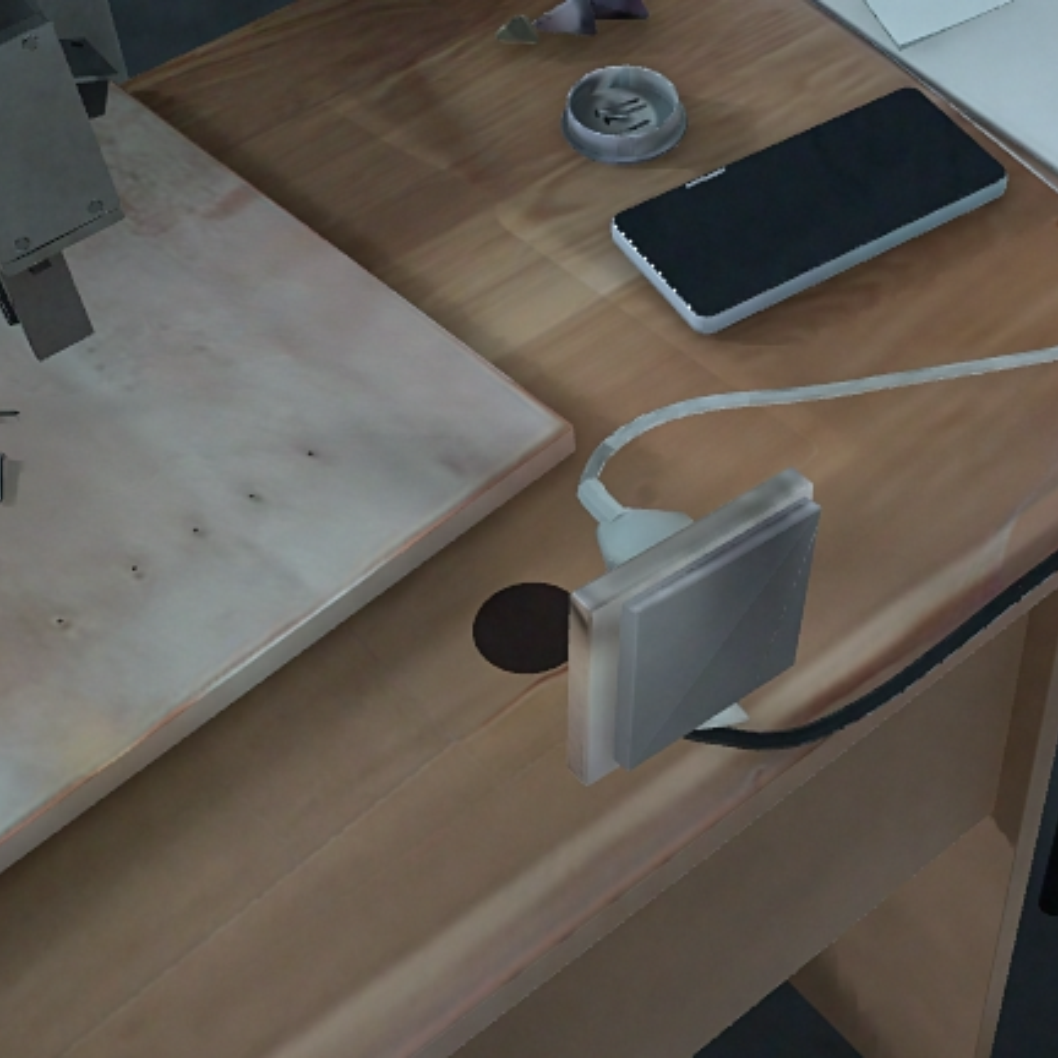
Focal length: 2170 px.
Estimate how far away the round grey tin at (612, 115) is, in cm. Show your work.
Physical size ≈ 5.7 cm
Opposite edges: (563, 115), (685, 115)
Size in pixels = 685 - 563 = 122 px
Depth = focal length × physical size / size in pixels = 2170 × 5.7 / 122 = 101.4 cm
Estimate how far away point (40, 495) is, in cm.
84.4
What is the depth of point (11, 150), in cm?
68.2
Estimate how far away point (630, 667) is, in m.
0.656
